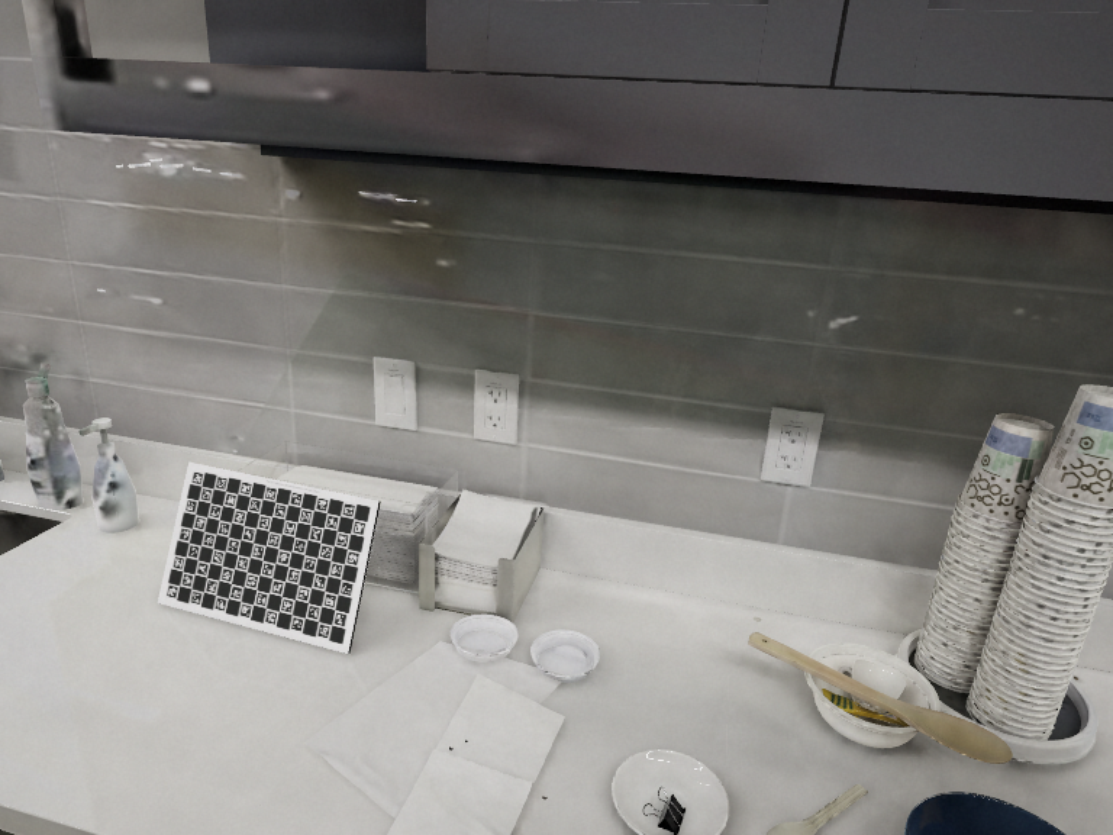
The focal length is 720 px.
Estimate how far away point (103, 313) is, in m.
1.246
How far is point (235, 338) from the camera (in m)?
1.200
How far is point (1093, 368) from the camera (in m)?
0.915
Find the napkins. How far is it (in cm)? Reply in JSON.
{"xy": [493, 539], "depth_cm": 107.7}
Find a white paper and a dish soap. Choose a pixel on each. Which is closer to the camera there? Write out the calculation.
White paper: at (484, 766), depth: about 79.2 cm
Dish soap: at (51, 493), depth: about 125.1 cm
Depths: 79.2 < 125.1
Closer to the camera: white paper
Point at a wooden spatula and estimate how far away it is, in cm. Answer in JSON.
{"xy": [949, 735], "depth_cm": 80.2}
